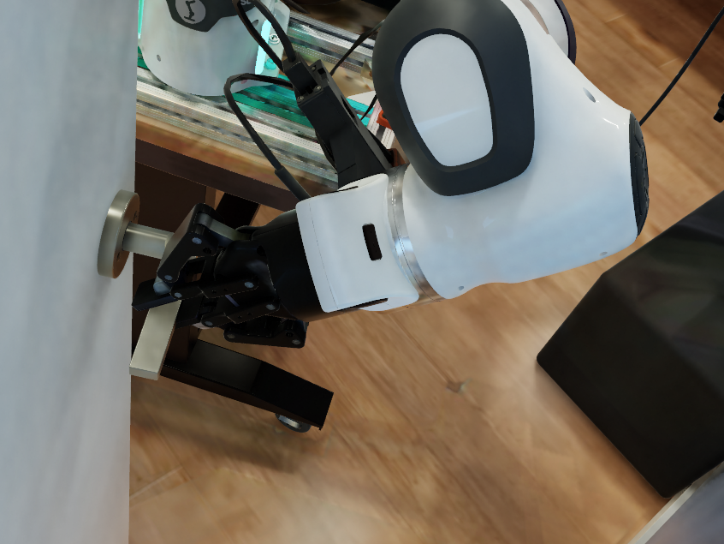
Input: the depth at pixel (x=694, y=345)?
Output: 1.48 meters
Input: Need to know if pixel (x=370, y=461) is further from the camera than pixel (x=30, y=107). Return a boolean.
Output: true
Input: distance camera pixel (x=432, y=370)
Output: 1.74 meters
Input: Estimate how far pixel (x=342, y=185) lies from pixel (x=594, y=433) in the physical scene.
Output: 1.35 meters
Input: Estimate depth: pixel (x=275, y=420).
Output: 1.60 meters
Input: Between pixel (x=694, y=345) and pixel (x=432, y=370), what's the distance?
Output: 0.53 meters
